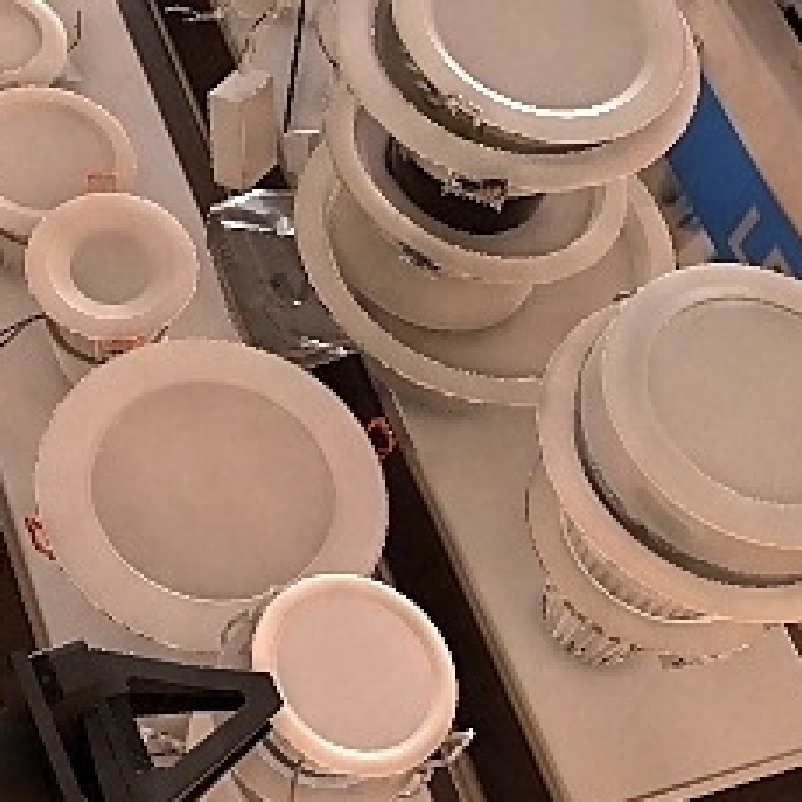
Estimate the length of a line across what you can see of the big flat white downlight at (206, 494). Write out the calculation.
Real size ≈ 17.3 cm
Edge pixels: (42, 440), (381, 553)
Apparent size = √((381 - 42)² + (553 - 440)²) = 357 px
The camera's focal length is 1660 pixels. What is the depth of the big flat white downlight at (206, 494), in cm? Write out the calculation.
Depth = focal length · real size / apparent size = 1660 · 17.3 / 357 = 80.4 cm
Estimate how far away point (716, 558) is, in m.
0.731
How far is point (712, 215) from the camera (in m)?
1.114
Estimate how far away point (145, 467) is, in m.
0.811
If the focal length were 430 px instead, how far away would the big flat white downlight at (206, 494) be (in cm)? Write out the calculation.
Depth = focal length · real size / apparent size = 430 · 17.3 / 357 = 20.8 cm
